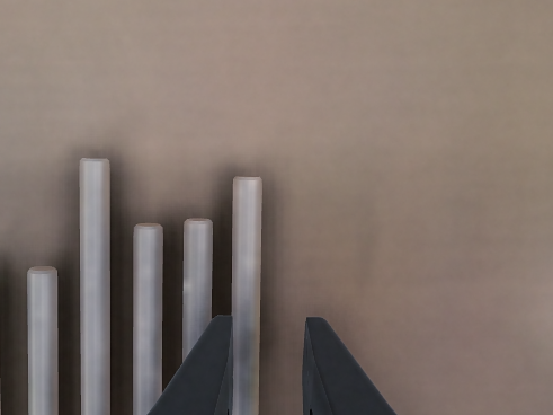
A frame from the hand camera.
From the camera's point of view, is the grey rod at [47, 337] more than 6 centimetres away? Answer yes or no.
yes
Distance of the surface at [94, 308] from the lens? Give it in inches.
4.4 inches
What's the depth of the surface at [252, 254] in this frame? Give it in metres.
0.113 metres
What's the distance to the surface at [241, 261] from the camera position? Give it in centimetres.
11.3 centimetres
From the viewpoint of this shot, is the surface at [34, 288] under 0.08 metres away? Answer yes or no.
no
